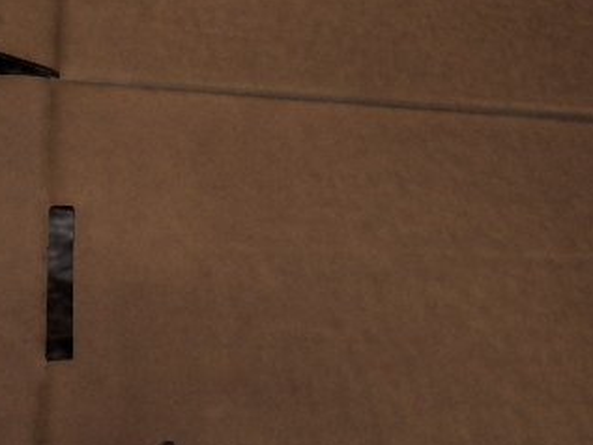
| the surface at (40,242) vs the surface at (378,88) nearer camera | The surface at (40,242). |
| the surface at (300,66) z distance from camera | 178 mm. |
| more remote of the surface at (285,98) and the surface at (361,290) | The surface at (285,98). |
| sensor-to-surface at (532,356) distance | 150 mm. |
| the surface at (182,300) distance from lens | 137 mm. |
| the surface at (378,88) / the surface at (285,98) distance | 21 mm. |
